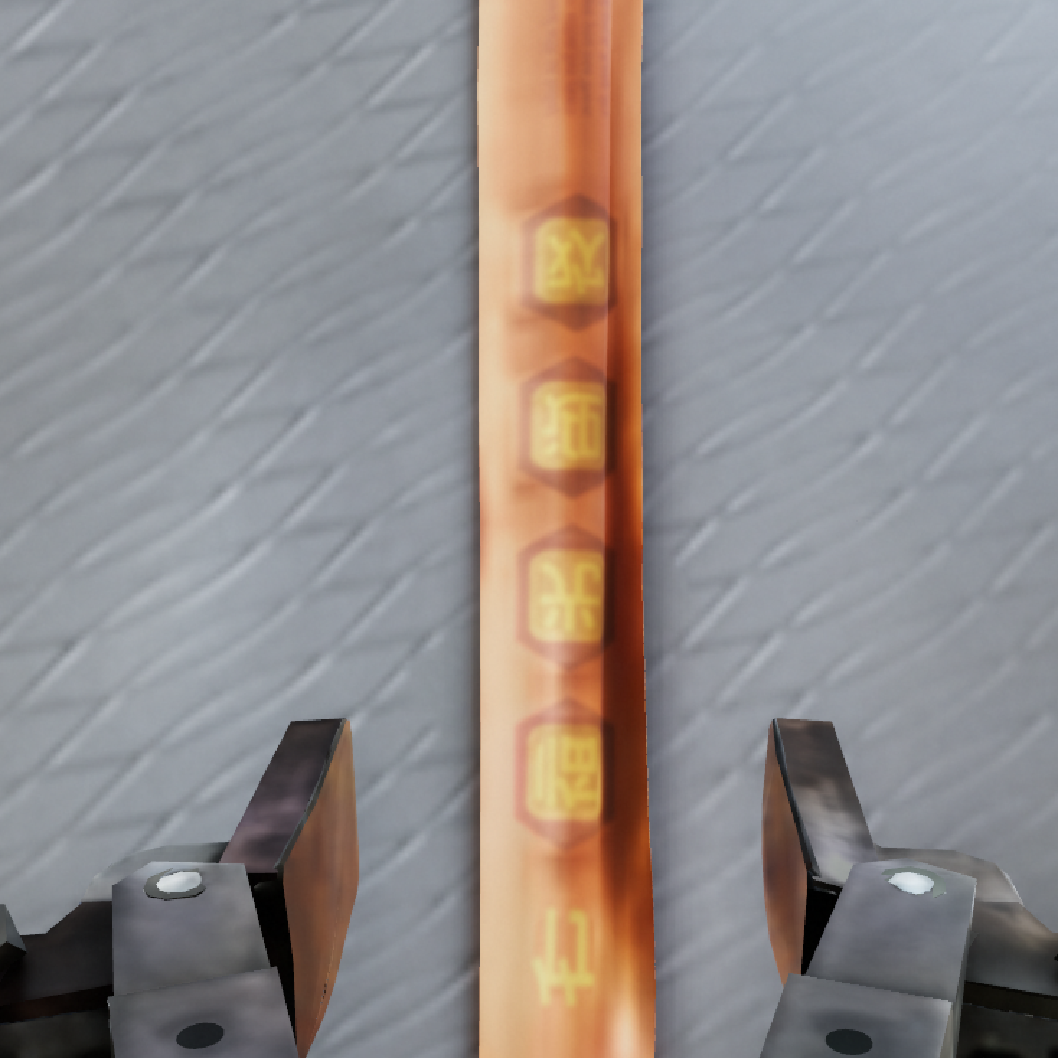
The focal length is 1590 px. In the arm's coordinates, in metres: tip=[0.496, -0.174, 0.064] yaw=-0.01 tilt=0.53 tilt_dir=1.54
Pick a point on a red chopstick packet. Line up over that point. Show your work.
Red chopstick packet: pixel (581, 973)
Spot straight below the gripper: (568, 811)
Offset right in the image ≈ 0.002 m
Offset up in the image ≈ -0.024 m
Image right, in the arm's axes = (cos(yaw), sin(yaw)) = (cos(-0.01), sin(-0.01)) = (1.000, -0.010)
Image up, in the arm's axes = (-sin(yaw), cos(yaw)) = (0.010, 1.000)
Move = offset right · image right + offset up · image up = 0.002 · (1.000, -0.010) + (-0.024) · (0.010, 1.000) = (0.002, -0.024) m
New position = tip + move = (0.496, -0.174) + (0.002, -0.024) = (0.498, -0.198) m
Distance to move = √(0.002² + (-0.024)²) = 0.024 m
Lined up before the move (within 0.02 m)? 0.024 ≥ 0.02, so no
